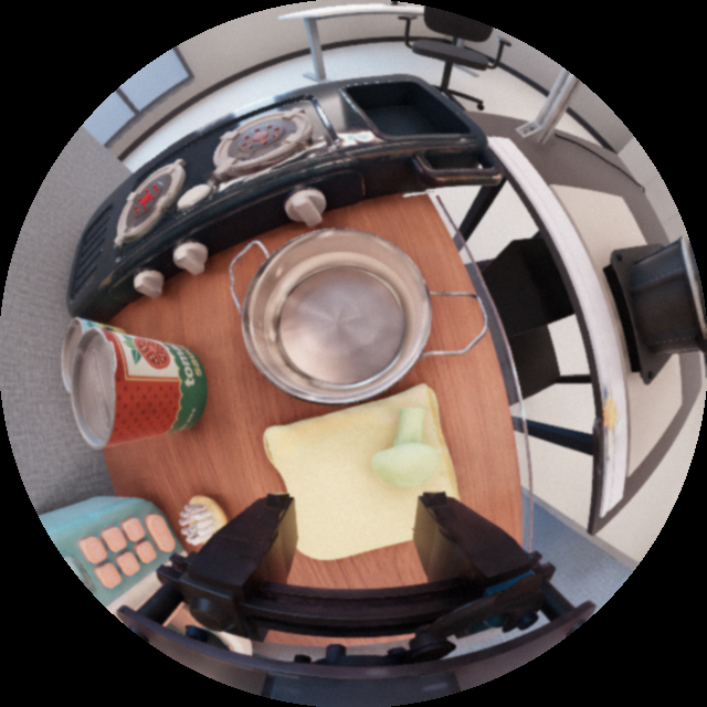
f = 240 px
I want to know how far the yellow brush at (202,526) is from the camera. In centimetres, please. Format: JSON
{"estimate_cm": 10.7}
I want to know how far the red tomato can at (135,370) is from the camera. In centimetres, please. Format: JSON
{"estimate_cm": 8.8}
I want to know how far the silver metal pot at (337,322) is from the camera. In centimetres, please. Format: JSON
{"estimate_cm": 14.9}
I want to know how far the green toy vegetable at (404,455) is from the camera. In centimetres, please. Format: JSON
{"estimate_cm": 10.1}
I want to know how far the black toy stove at (198,177) is from the camera. In centimetres, please. Format: JSON
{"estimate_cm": 12.8}
I want to know how far the point at (587,421) is from the camera. In centimetres, please. Format: JSON
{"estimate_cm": 76.7}
